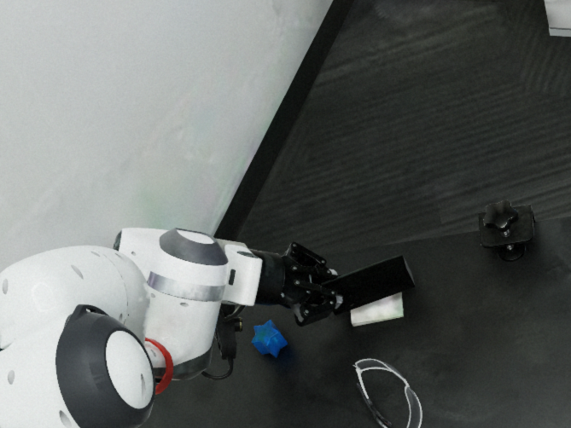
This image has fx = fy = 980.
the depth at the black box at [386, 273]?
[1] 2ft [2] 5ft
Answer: 2
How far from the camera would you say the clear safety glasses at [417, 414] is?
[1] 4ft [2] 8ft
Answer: 1
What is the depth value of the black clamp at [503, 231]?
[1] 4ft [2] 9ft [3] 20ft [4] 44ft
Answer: 1
